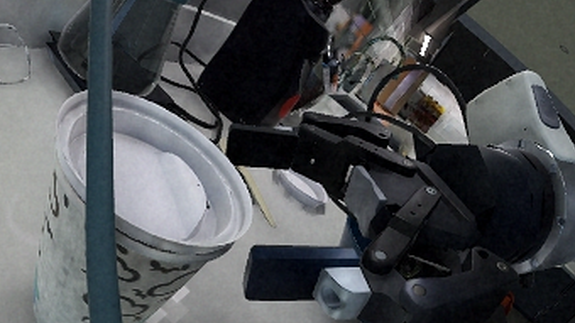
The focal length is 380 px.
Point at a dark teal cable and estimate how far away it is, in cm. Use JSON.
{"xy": [109, 298], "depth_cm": 7.6}
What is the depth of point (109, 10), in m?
0.12
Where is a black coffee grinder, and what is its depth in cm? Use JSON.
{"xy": [271, 38], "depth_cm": 56.3}
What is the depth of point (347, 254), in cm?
12.7
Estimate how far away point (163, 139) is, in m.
0.18
